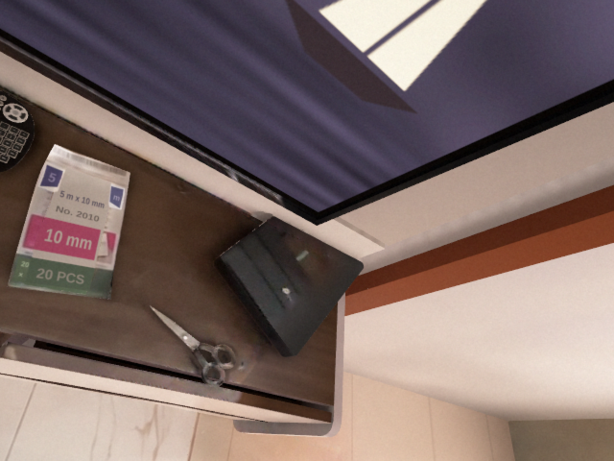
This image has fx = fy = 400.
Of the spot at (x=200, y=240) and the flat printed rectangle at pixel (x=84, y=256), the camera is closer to the flat printed rectangle at pixel (x=84, y=256).
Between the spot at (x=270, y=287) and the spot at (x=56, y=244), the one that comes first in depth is the spot at (x=56, y=244).
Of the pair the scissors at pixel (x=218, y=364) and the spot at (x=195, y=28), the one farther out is the scissors at pixel (x=218, y=364).
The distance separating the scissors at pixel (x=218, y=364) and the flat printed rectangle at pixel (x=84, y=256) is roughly 217 mm.
